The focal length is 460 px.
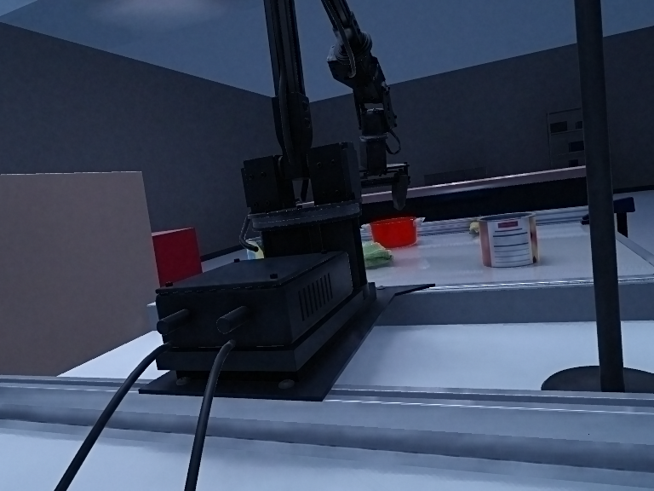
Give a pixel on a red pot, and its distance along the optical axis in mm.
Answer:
(395,231), 814 mm

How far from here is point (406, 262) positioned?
0.671 metres

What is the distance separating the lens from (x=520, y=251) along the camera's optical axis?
1.760ft

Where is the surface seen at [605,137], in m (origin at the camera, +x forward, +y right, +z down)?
(0.242, 0.147, -0.057)

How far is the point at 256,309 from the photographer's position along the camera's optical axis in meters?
0.254

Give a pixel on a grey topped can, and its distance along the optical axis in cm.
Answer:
(519, 247), 53.6 cm

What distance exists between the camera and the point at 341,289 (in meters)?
0.332

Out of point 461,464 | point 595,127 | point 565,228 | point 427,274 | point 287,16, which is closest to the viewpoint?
point 461,464

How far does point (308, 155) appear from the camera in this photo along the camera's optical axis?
1.221 ft

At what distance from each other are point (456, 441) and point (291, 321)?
10.4 centimetres

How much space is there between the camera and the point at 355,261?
38.1 centimetres

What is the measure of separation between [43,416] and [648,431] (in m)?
0.371

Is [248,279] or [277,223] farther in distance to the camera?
[277,223]

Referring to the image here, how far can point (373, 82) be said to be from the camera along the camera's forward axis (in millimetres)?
592

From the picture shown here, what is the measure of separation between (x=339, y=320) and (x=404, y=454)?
10.5 cm

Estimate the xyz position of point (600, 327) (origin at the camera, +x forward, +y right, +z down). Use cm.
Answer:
(25.8, 15.4, 4.6)

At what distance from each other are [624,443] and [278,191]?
28.6 centimetres

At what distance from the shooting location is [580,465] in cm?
20.2

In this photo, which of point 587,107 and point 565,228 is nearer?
point 587,107
